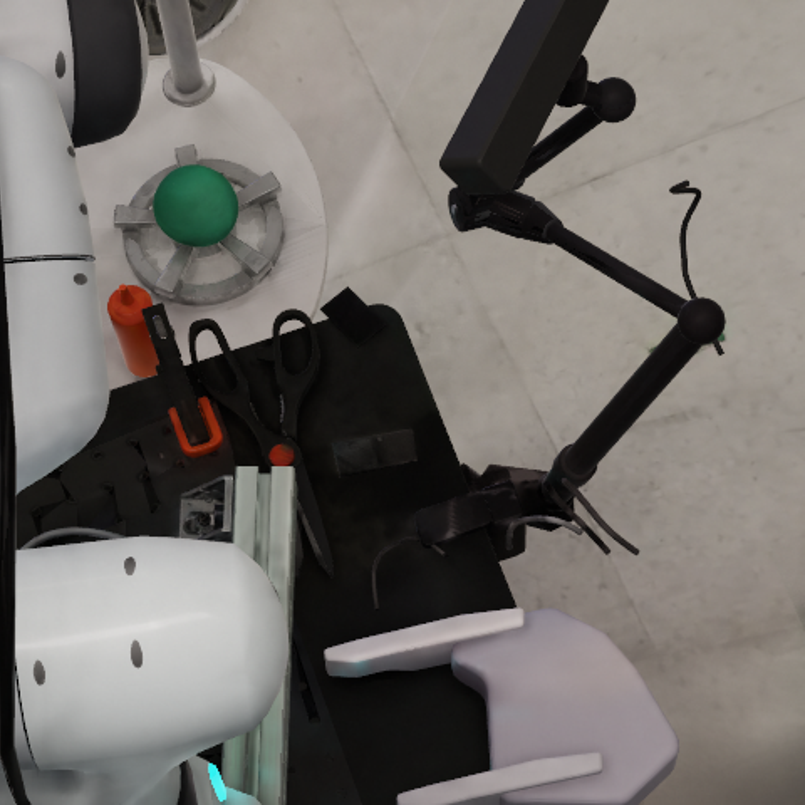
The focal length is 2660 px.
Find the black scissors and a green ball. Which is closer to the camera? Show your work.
Black scissors: pixel (272, 451), depth ≈ 178.3 cm
Green ball: pixel (195, 210), depth ≈ 210.1 cm
Comparison: 178.3 < 210.1
Answer: black scissors
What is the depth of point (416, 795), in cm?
163.6
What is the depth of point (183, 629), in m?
1.270
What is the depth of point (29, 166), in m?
1.291
